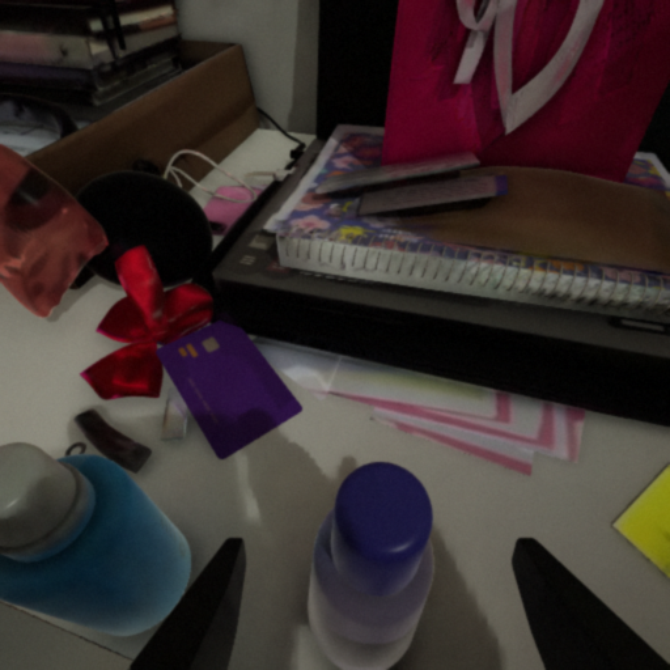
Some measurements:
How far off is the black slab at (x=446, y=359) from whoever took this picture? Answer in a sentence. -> In camera coordinates, the black slab at (x=446, y=359) has a depth of 0.242 m.
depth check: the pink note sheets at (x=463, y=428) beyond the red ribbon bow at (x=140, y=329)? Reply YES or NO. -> NO
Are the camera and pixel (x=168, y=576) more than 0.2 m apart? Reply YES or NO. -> NO
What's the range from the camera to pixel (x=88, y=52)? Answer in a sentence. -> In this image, the depth of pixel (x=88, y=52) is roughly 0.367 m.
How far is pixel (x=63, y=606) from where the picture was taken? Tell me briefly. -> The range from the camera to pixel (x=63, y=606) is 0.115 m.
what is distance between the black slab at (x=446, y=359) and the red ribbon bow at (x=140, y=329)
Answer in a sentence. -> In the real scene, the black slab at (x=446, y=359) and the red ribbon bow at (x=140, y=329) are separated by 0.196 m, point to point.
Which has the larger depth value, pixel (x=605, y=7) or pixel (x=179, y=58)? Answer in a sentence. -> Comparing pixel (x=605, y=7) with pixel (x=179, y=58), the object at greater depth is pixel (x=179, y=58).
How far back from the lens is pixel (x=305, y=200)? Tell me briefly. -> Looking through the camera, pixel (x=305, y=200) is about 0.297 m away.
